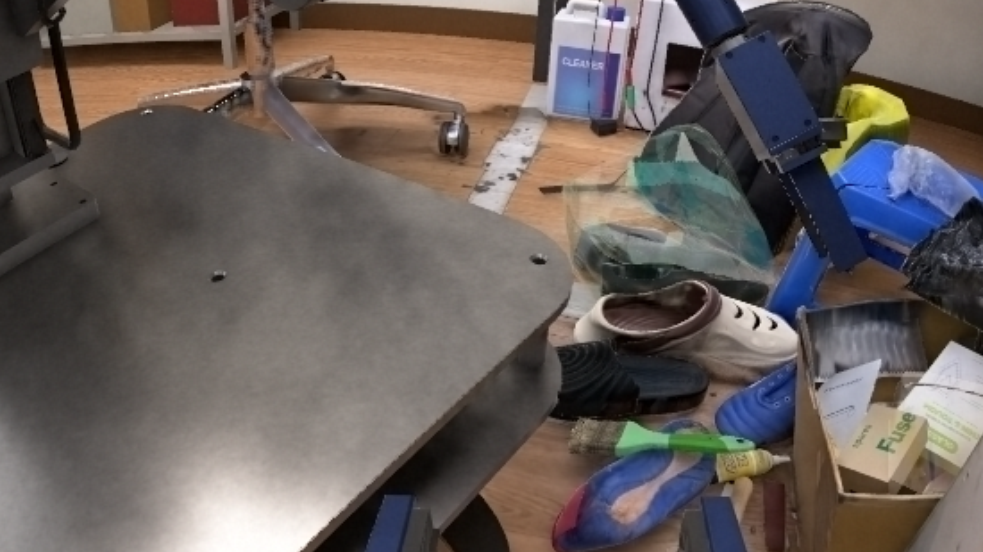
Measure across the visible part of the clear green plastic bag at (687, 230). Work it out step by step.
Actual size ≈ 27.5 cm
Endpoints: (579, 279), (749, 203)
Size in the image = √((749 - 579)² + (279 - 203)²) = 186 px
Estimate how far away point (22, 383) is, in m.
0.33
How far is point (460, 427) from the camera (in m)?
0.46
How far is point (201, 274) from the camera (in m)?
0.42
